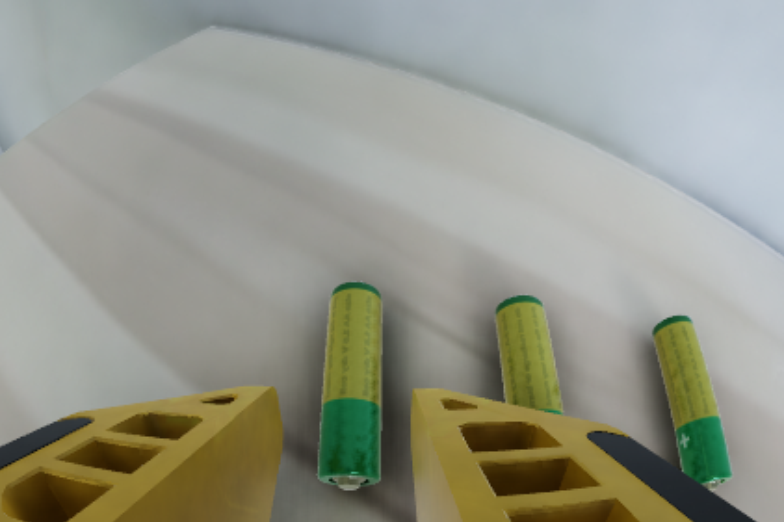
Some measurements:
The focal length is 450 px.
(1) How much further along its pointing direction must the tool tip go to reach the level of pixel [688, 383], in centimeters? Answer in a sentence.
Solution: In the gripper's forward direction, the gap from the tips to pixel [688, 383] measures 1.5 cm.
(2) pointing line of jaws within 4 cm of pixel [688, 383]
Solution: No
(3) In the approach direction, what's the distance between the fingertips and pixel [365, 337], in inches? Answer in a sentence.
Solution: The fingertips would come level with pixel [365, 337] after a forward move of 1.0 in.
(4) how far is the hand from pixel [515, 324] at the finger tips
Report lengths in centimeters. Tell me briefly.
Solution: Straight-line range from the fingertips to pixel [515, 324]: 5.0 cm.
